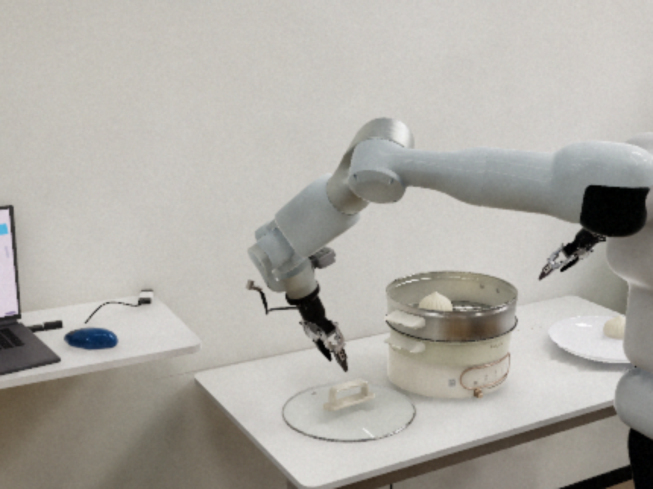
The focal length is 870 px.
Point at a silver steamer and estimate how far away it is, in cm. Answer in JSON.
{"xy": [471, 325], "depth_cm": 183.9}
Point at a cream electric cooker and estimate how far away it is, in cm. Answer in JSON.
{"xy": [454, 356], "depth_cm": 186.8}
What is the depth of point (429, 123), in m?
2.151
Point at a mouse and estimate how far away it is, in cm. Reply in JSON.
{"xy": [90, 333], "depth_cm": 161.1}
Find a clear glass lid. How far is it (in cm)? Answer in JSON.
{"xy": [350, 413], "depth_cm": 180.6}
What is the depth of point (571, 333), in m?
2.288
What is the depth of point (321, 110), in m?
1.990
